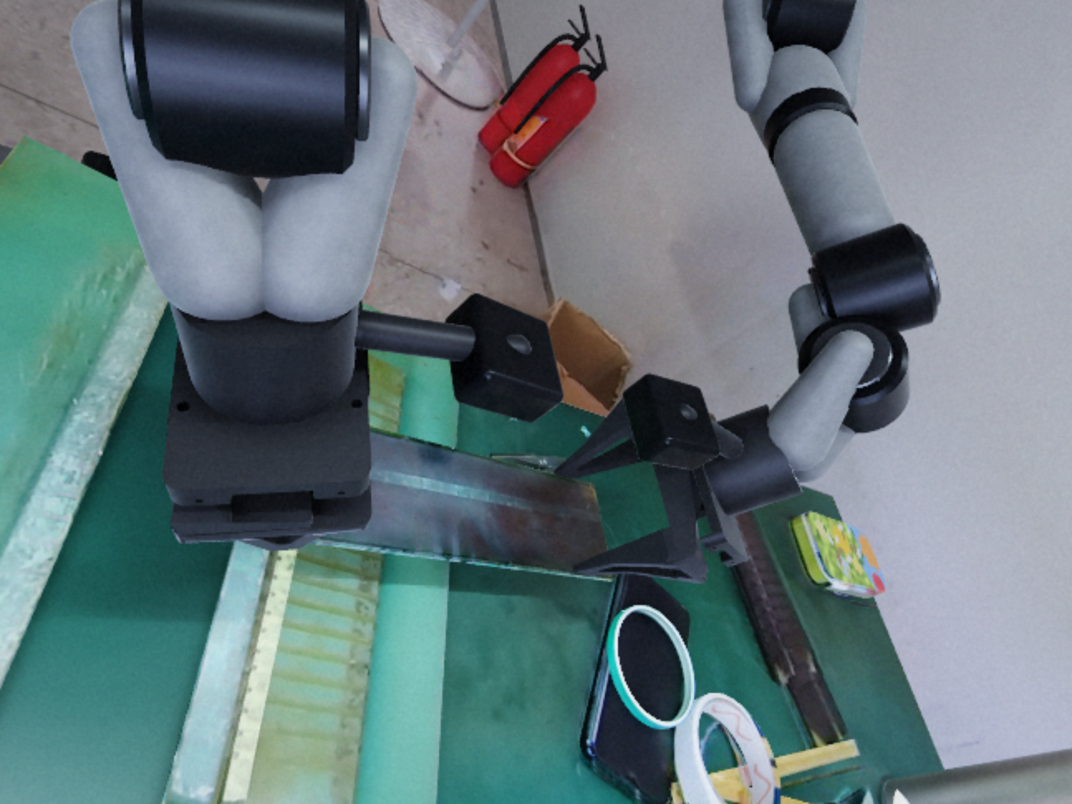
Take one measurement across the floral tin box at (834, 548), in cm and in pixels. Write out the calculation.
Physical span ≈ 9.3 cm
Edges: (821, 515), (852, 594)
Span in pixels = √((852 − 821)² + (594 − 515)²) = 85 px
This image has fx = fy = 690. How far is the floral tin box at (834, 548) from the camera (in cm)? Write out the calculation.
Depth = focal length × physical span ÷ span in pixels = 690 × 9.3 ÷ 85 = 75.5 cm
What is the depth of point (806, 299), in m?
0.427
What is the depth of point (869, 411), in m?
0.387
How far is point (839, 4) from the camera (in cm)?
52.5
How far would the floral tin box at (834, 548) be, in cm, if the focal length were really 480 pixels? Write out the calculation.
Depth = focal length × physical span ÷ span in pixels = 480 × 9.3 ÷ 85 = 52.5 cm
